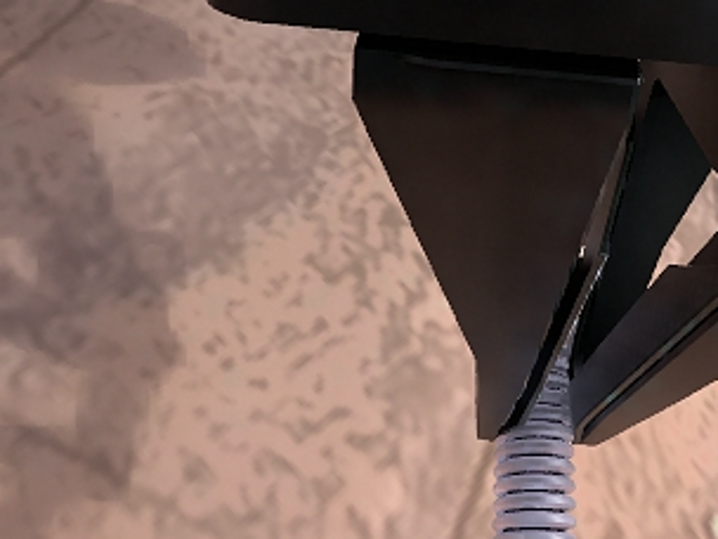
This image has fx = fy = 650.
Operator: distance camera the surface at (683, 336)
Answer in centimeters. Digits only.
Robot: 7.3
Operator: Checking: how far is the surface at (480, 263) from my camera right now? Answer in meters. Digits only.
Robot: 0.063
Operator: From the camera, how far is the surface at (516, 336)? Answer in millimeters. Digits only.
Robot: 75
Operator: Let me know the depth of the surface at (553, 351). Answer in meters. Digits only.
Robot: 0.076
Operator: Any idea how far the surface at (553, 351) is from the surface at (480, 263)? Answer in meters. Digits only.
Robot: 0.020
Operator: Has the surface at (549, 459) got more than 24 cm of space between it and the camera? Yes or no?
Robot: no
